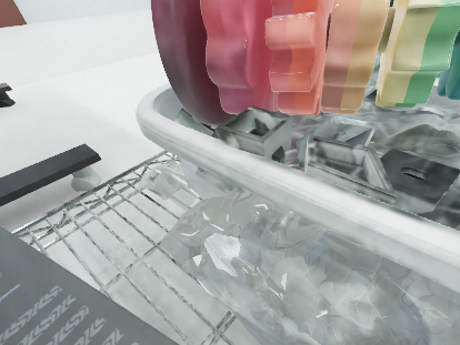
The physical width of the grey hollow block at pixel <266, 125> comes out to 4.5 cm.
From the viewpoint of this photo, the grey hollow block at pixel <266, 125> is 16.1 cm away.
